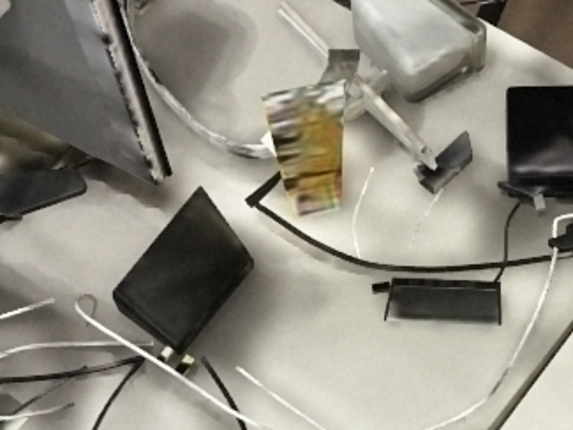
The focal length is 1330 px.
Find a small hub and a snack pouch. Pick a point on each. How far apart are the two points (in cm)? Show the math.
Small hub: pixel (473, 298), depth ≈ 121.3 cm
Snack pouch: pixel (312, 138), depth ≈ 120.2 cm
Difference across the image ≈ 20.4 cm
Depth difference = 121.3 - 120.2 = 1.1 cm
Total distance = √(difference across the image² + depth difference²) = √(20.4² + 1.1²) = 20.4 cm
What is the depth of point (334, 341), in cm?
123.3
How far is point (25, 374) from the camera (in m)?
1.217
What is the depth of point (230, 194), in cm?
130.4
